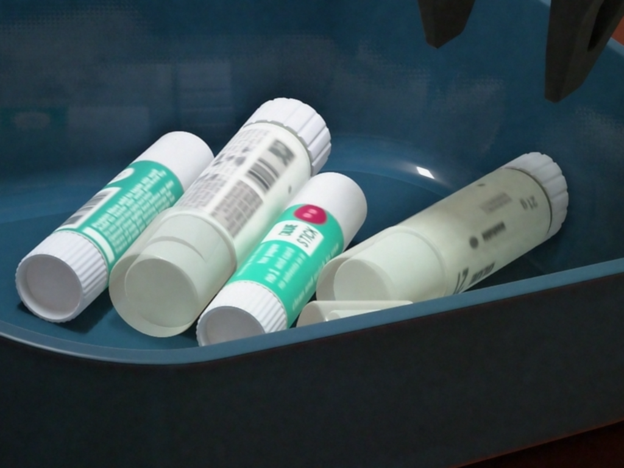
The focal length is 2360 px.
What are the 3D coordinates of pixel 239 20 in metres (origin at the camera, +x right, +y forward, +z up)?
(-0.020, 0.641, 0.058)

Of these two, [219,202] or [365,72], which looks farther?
[365,72]

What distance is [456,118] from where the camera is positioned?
0.674 meters

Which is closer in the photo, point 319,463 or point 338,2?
point 319,463

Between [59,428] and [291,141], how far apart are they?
17.3cm

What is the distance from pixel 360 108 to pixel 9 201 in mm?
114

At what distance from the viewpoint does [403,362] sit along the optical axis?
0.507 meters

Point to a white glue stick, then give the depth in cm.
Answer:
[480,242], 61.3 cm

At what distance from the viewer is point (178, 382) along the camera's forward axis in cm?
46.7

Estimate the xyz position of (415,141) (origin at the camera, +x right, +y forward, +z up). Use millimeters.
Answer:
(30, 679, 27)

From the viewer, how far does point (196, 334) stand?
0.581m

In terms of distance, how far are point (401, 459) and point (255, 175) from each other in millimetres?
104

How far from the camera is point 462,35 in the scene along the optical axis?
0.668m

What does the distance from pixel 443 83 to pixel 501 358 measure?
160mm

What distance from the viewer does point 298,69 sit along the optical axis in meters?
0.660

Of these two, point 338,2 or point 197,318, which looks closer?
point 197,318

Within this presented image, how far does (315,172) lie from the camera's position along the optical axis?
64.0 cm

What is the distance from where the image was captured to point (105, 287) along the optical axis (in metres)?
0.579
